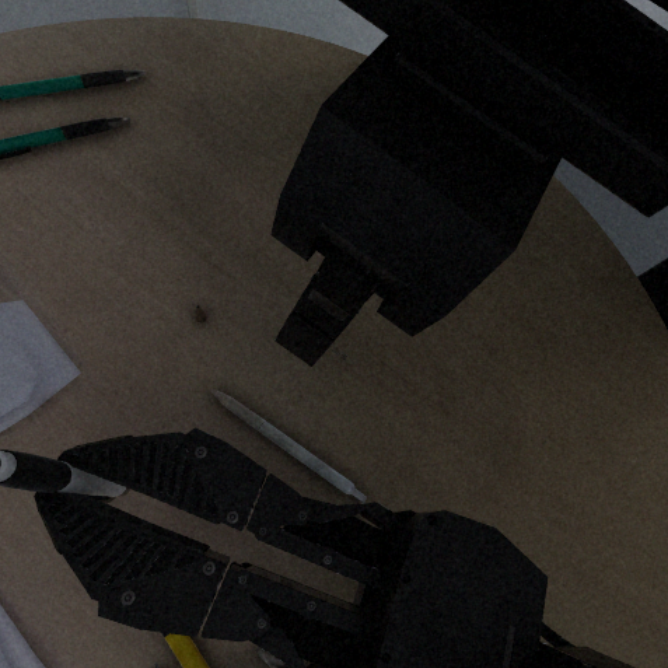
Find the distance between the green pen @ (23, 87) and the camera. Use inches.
15.1 in.
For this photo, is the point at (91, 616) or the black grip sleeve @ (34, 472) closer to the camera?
The black grip sleeve @ (34, 472).
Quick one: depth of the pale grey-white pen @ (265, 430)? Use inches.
12.0 in.
